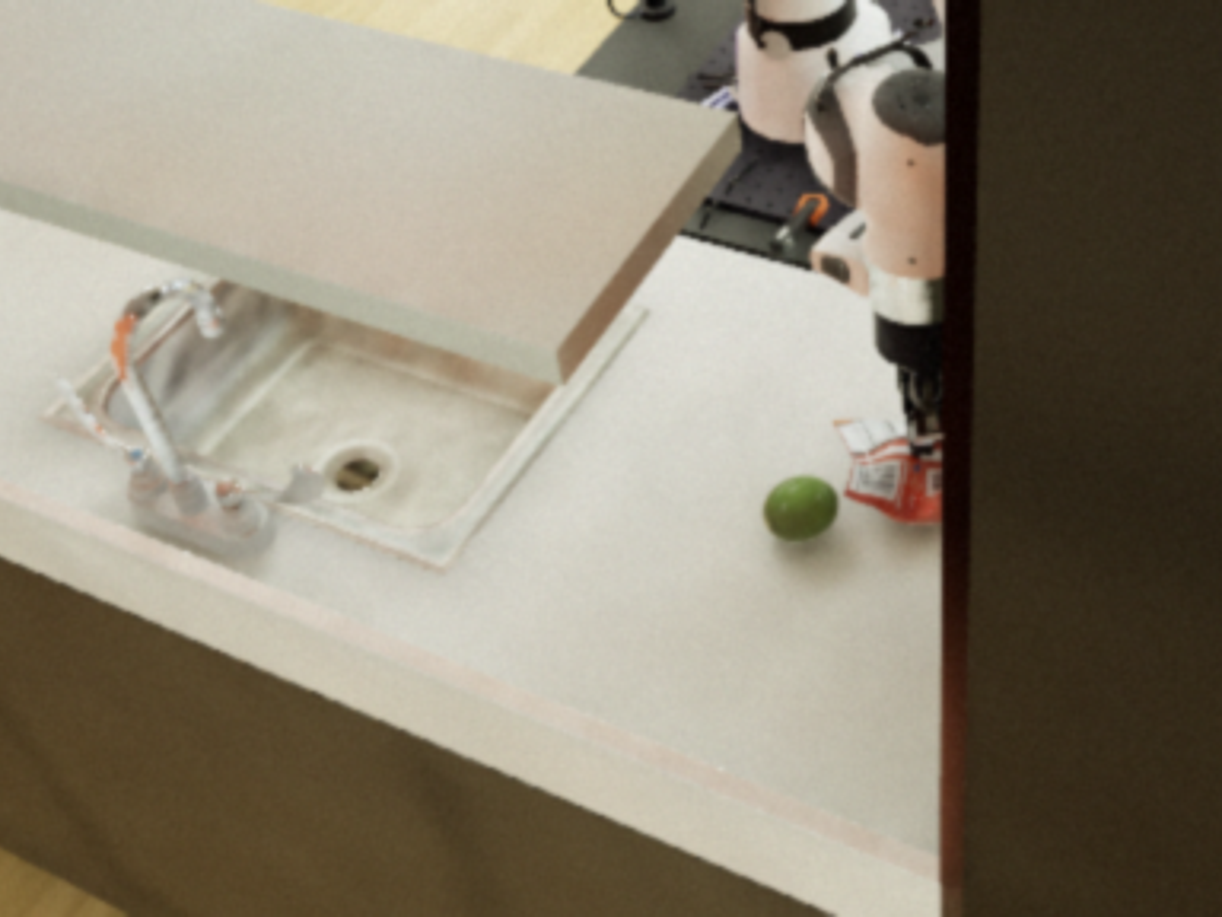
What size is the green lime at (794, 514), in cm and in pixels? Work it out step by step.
Actual size ≈ 6.3 cm
Edges: (773, 536), (826, 482)
Size in the image = sqrt((826 - 773)^2 + (536 - 482)^2) = 76 px
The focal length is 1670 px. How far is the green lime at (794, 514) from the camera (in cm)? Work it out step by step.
Depth = focal length * actual size / size in the image = 1670 * 6.3 / 76 = 138.4 cm
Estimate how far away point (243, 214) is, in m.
0.974
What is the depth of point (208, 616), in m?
1.360
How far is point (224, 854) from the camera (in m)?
1.807
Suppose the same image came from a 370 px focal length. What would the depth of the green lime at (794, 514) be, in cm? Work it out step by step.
Depth = focal length * actual size / size in the image = 370 * 6.3 / 76 = 30.7 cm
